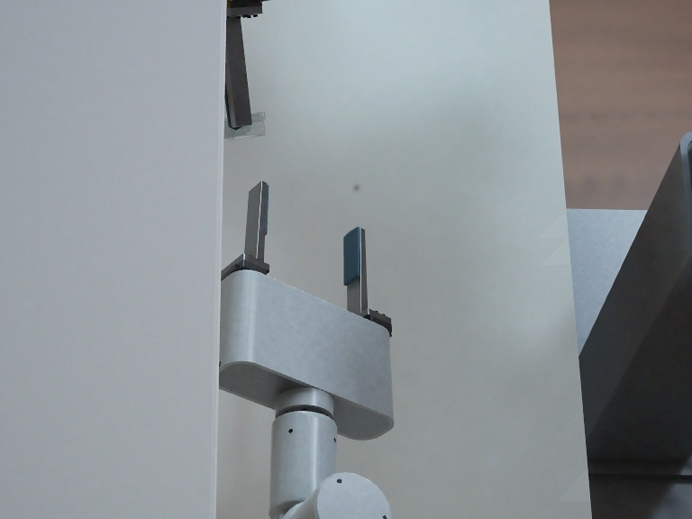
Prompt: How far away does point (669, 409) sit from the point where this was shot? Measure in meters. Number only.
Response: 1.62

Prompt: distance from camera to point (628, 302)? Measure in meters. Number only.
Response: 1.53

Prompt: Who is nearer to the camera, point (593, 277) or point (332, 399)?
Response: point (332, 399)

